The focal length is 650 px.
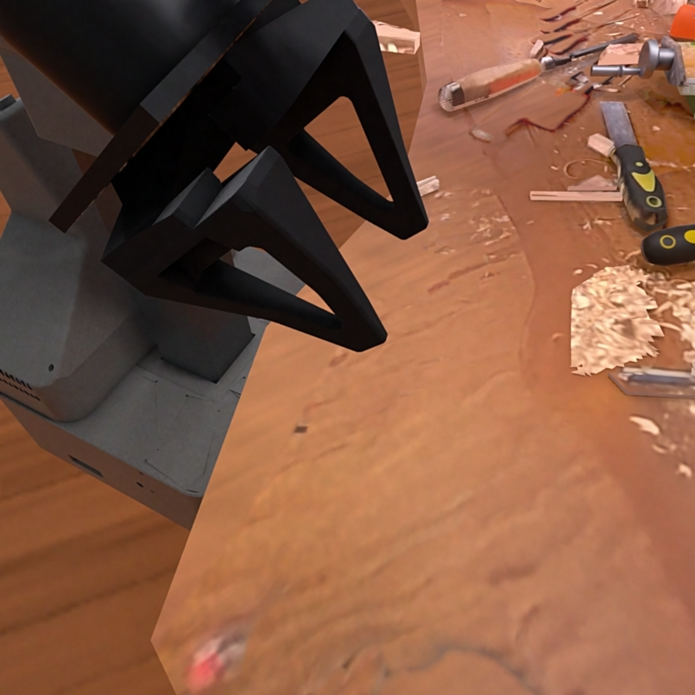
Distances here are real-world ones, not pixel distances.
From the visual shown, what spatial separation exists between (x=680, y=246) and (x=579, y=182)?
124mm

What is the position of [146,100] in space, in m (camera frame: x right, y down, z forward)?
(-0.046, -0.057, 0.148)

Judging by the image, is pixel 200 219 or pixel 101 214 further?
pixel 101 214

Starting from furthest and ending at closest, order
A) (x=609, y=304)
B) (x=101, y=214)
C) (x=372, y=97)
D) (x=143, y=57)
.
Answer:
(x=101, y=214), (x=609, y=304), (x=372, y=97), (x=143, y=57)

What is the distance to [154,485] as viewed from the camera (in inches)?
40.22

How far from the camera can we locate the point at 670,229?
0.501 m

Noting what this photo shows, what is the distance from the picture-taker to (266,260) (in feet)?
4.200

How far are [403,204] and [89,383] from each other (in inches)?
35.81

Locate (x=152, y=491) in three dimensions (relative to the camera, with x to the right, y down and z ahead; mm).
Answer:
(-321, 237, 1063)

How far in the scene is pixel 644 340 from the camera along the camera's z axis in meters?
0.472

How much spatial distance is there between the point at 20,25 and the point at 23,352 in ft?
3.057

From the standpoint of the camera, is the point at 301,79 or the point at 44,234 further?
the point at 44,234

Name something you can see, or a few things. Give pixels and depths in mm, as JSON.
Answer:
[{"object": "wooden handled chisel", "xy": [501, 82], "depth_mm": 668}, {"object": "bench vise", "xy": [678, 54], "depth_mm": 627}, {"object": "wooden offcut", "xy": [611, 53], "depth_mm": 707}]

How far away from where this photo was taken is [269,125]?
0.591 feet

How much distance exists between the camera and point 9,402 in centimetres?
110.5

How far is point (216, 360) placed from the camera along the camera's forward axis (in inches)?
42.20

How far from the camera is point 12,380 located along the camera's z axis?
1.017 m

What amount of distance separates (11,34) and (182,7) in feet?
0.156
